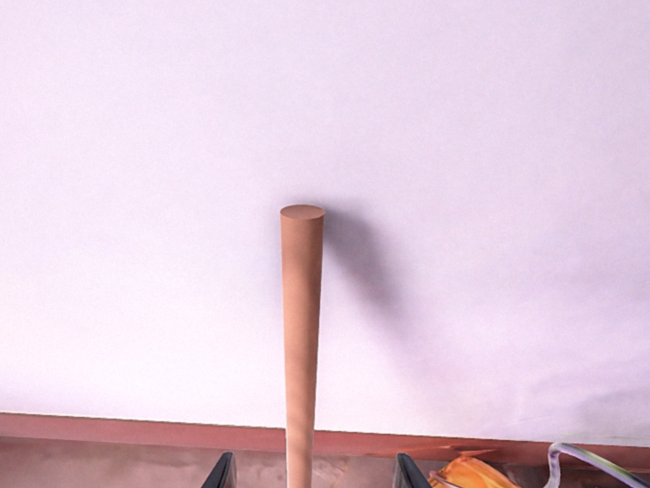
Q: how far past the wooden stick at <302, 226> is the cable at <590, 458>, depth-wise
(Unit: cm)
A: Relative to the camera, the cable at <590, 458> is deeper than the wooden stick at <302, 226> by 8.1 cm.
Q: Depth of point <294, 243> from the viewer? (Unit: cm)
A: The z-distance from the camera to point <294, 243> is 11.8 cm.
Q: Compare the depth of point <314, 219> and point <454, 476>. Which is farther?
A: Comparing how far point <314, 219> and point <454, 476> are from the camera, the farther is point <454, 476>.
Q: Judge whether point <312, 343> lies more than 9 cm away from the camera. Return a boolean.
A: true
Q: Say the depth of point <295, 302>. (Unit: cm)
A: In this image, the depth of point <295, 302> is roughly 13.0 cm.
